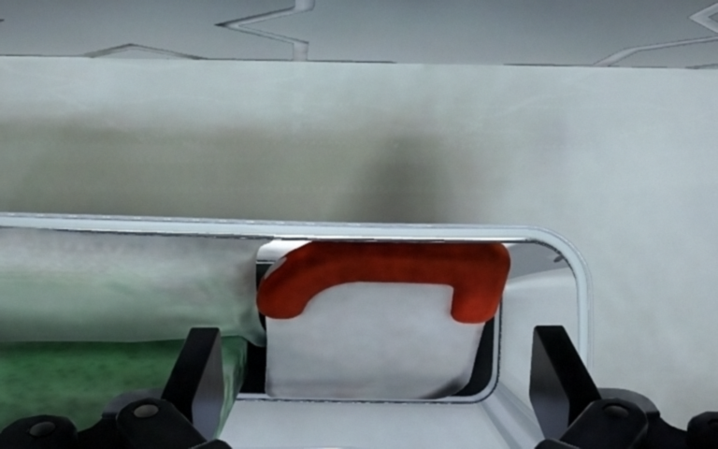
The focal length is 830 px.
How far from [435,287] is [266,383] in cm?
7.1

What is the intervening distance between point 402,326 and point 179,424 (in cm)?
11.2

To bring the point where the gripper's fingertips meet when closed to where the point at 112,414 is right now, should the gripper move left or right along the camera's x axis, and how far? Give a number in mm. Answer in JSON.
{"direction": "left", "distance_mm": 56}

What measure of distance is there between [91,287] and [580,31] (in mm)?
160

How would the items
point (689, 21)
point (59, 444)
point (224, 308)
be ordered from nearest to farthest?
point (59, 444), point (689, 21), point (224, 308)

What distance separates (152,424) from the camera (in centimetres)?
15.9

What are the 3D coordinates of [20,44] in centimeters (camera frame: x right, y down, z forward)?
(-10.7, -5.7, 26.3)

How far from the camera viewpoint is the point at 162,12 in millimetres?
222

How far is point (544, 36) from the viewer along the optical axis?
0.25m

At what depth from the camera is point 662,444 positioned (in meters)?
0.16

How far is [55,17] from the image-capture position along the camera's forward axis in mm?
227

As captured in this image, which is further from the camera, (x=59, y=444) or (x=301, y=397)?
(x=301, y=397)

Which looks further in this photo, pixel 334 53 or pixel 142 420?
pixel 334 53

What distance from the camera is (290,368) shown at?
0.27 m

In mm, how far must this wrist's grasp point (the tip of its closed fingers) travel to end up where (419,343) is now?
50

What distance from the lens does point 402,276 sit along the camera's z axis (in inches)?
9.41

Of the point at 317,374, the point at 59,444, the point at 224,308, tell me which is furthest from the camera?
the point at 317,374

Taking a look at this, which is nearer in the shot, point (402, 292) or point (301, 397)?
point (402, 292)

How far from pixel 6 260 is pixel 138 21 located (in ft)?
0.25

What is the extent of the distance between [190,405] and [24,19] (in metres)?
0.12

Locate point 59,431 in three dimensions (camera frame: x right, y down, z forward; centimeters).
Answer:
(-5.7, 3.9, 15.7)

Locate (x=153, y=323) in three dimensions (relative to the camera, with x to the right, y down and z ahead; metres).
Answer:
(-0.064, 0.031, 0.259)

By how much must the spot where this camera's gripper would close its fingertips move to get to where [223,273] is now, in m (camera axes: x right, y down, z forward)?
(-0.043, -0.018, 0.017)

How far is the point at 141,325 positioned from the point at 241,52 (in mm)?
94

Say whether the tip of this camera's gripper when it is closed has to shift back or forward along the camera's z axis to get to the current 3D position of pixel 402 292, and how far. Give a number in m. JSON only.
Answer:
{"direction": "forward", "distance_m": 0.028}

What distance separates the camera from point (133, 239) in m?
0.23

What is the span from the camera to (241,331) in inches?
10.72
